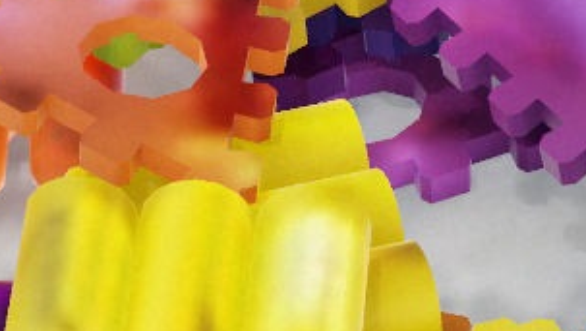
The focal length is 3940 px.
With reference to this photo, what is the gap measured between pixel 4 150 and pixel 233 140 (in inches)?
1.73

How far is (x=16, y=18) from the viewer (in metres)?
0.54

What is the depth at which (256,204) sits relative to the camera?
0.53 metres

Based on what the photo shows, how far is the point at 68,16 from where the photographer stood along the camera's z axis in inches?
21.35

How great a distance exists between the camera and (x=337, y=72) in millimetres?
573

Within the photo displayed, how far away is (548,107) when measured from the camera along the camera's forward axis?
0.55 m

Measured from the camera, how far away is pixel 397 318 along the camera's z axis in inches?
20.35

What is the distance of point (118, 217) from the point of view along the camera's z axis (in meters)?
0.51

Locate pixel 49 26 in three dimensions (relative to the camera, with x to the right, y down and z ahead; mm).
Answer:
(-33, -19, 541)

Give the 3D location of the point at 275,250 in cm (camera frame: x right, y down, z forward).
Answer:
(-0.2, 1.1, 50.2)

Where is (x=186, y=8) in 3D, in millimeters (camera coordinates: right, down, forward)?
(-15, -22, 545)

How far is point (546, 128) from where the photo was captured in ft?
1.87

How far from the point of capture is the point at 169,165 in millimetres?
529
